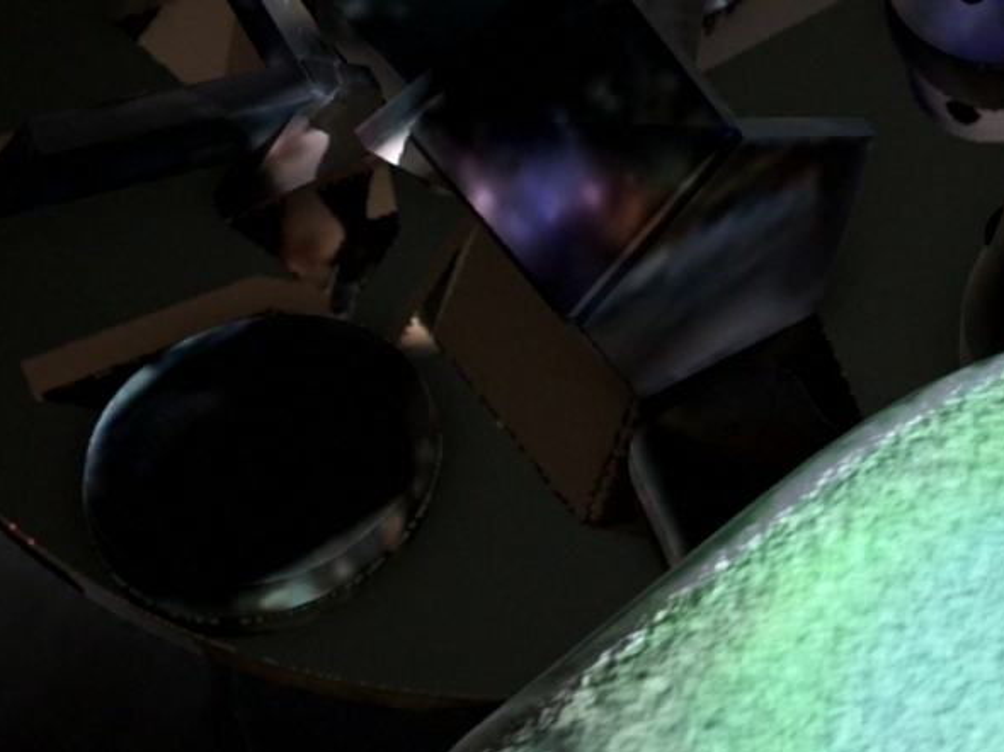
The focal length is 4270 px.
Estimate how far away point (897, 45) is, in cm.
128.8
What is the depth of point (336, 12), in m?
1.271
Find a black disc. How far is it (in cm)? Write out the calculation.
Position in the image: (189, 472)
Edge pixels: (86, 523), (435, 407)
Size in the image = √((435 − 86)² + (523 − 407)²) = 368 px
True size ≈ 10.3 cm
Depth = focal length × true size / size in the image = 4270 × 10.3 / 368 = 119.5 cm
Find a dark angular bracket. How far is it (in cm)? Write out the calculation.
Position in the image: (693, 222)
Edge pixels: (488, 19), (812, 312)
Size in the image = √((812 − 488)² + (312 − 19)²) = 437 px
True size ≈ 12.8 cm
Depth = focal length × true size / size in the image = 4270 × 12.8 / 437 = 125.1 cm
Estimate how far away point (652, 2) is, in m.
1.215
